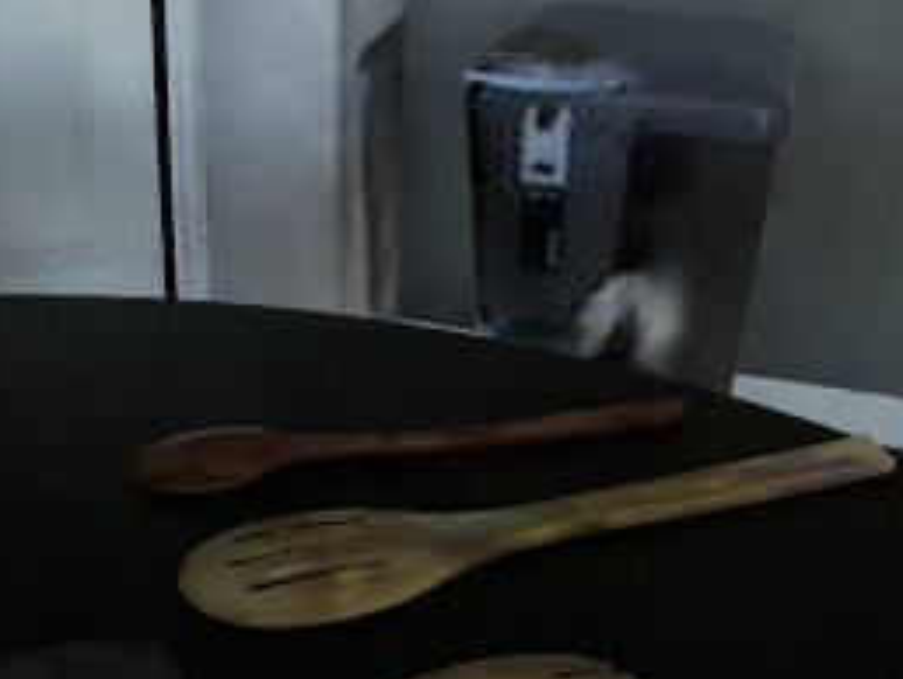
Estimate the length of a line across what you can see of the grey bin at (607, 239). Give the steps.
Actual span ≈ 37.1 cm
Opposite edges: (466, 143), (765, 211)
Span in pixels = √((765 − 466)² + (211 − 143)²) = 307 px
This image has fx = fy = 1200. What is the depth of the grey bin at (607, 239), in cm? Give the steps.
Distance = focal length × actual span / span in pixels = 1200 × 37.1 / 307 = 145.0 cm
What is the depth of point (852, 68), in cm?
166.6
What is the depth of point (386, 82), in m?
1.887
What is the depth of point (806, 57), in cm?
169.0
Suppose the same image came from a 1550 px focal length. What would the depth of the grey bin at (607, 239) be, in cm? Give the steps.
Distance = focal length × actual span / span in pixels = 1550 × 37.1 / 307 = 187.3 cm
